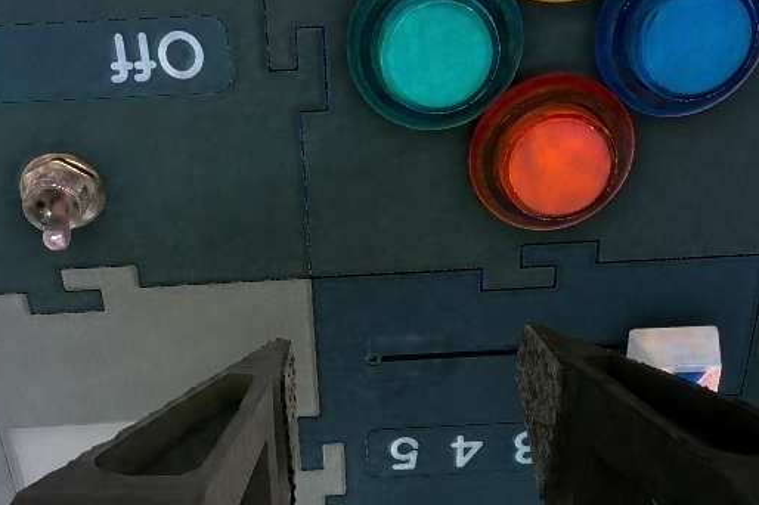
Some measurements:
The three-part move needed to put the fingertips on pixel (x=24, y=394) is 8.4 cm left, 3.4 cm down and 4.7 cm forward.
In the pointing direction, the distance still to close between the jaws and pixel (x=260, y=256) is 4.7 cm.
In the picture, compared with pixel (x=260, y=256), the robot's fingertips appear lower.
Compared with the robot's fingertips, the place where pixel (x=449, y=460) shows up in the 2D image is lower.
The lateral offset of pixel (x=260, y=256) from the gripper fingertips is 2.7 cm left.
